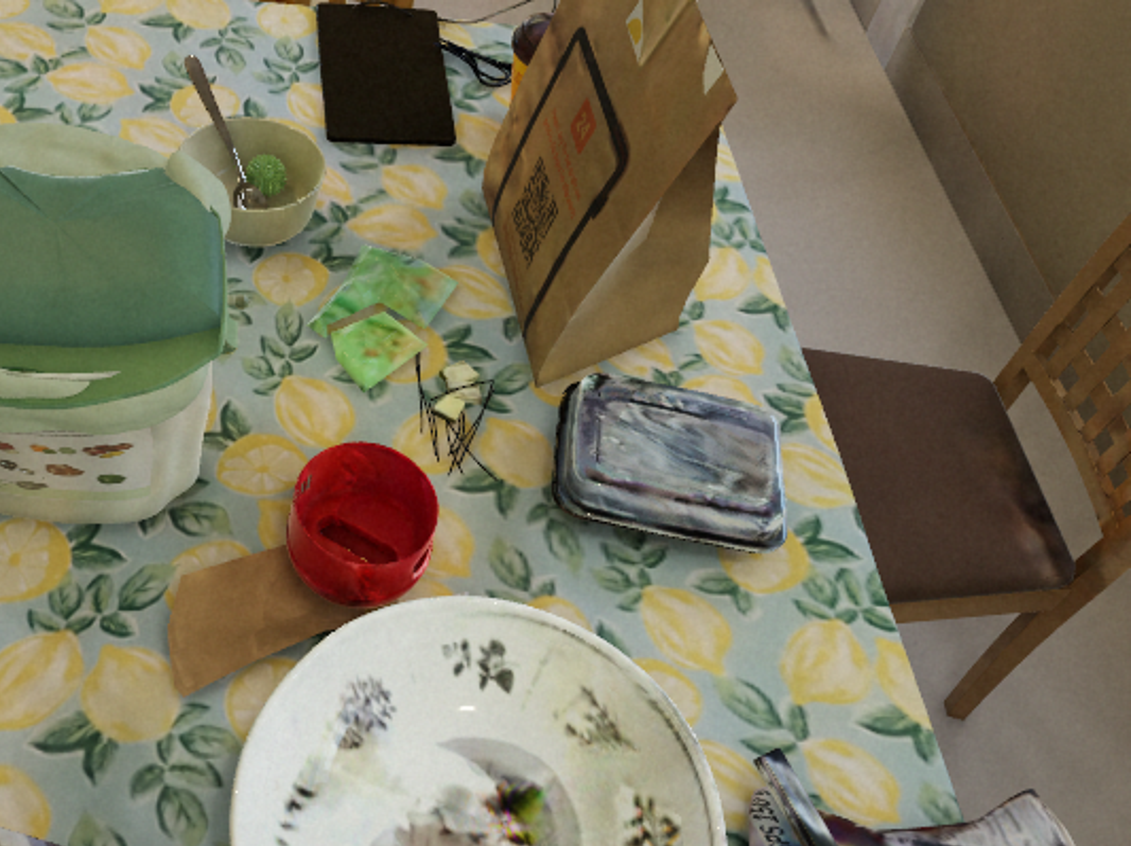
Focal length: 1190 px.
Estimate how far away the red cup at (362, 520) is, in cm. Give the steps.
True size ~ 13.6 cm
Endpoints: (343, 606), (380, 445)
Size in the image = sqrt((380 - 343)**2 + (606 - 445)**2) = 165 px
Depth = focal length * true size / size in the image = 1190 * 13.6 / 165 = 98.1 cm
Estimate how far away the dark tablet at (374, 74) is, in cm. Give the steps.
True size ~ 14.9 cm
Endpoints: (320, 74), (445, 74)
Size in the image = 445 - 320 = 125 px
Depth = focal length * true size / size in the image = 1190 * 14.9 / 125 = 141.8 cm
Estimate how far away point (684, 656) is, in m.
0.97
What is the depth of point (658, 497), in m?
0.99
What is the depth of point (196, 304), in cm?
81.1
